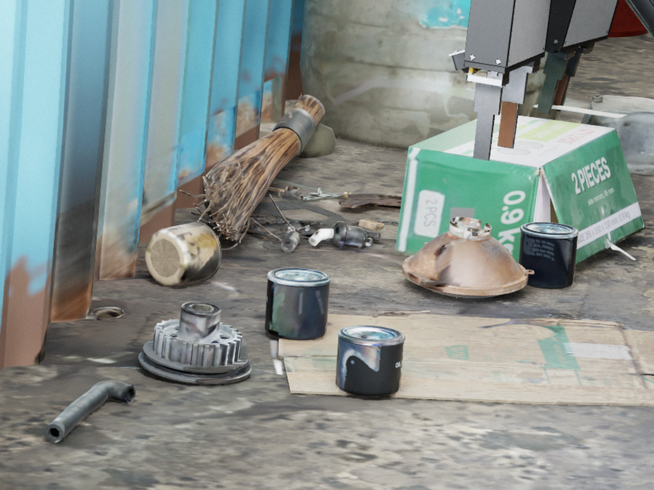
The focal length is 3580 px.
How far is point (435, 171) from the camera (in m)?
4.21
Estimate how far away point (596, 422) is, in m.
3.55
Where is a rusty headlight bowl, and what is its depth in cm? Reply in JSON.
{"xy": [456, 255], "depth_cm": 402.6}
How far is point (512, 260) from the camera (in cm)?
406.1
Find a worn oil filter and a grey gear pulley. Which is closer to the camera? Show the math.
Worn oil filter: pixel (172, 264), depth ≈ 397.2 cm
Grey gear pulley: pixel (203, 352), depth ≈ 357.8 cm
Comparison: 357.8 < 397.2
Answer: grey gear pulley
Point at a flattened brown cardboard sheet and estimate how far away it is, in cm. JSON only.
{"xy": [556, 364], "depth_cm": 375.6}
